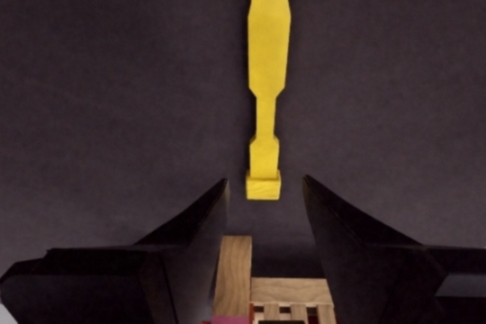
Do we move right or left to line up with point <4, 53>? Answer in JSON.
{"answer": "left"}
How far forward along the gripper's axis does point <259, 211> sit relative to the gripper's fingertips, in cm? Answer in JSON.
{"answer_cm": 5.6}
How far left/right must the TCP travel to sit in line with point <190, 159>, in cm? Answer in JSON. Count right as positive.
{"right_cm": -5.0}
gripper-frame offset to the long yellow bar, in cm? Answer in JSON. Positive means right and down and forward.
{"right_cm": 0.1, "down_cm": -6.4, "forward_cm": 1.3}
